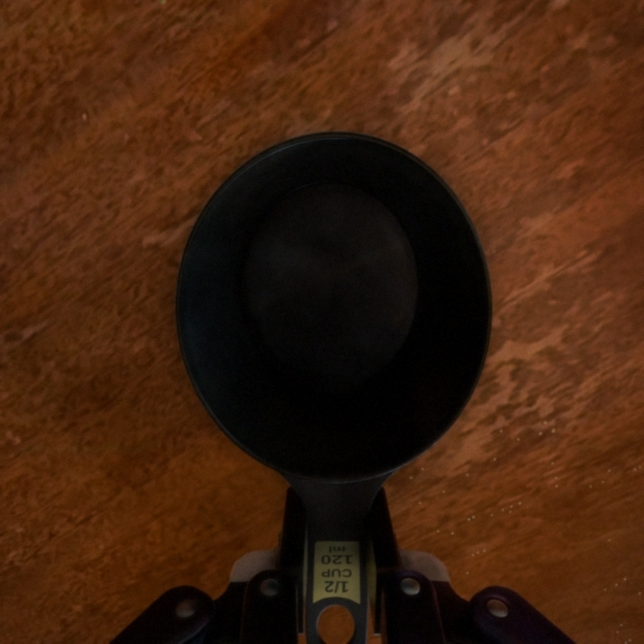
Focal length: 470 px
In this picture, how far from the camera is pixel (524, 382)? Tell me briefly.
Estimated at 17.0 centimetres.
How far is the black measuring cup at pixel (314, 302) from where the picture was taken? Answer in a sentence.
Its depth is about 15.8 centimetres.
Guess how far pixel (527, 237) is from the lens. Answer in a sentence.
It's roughly 15.6 centimetres from the lens.
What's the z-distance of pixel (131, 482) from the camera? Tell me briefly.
Approximately 18.4 centimetres.
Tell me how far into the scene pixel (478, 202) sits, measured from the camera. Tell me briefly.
Somewhere near 15.3 centimetres.
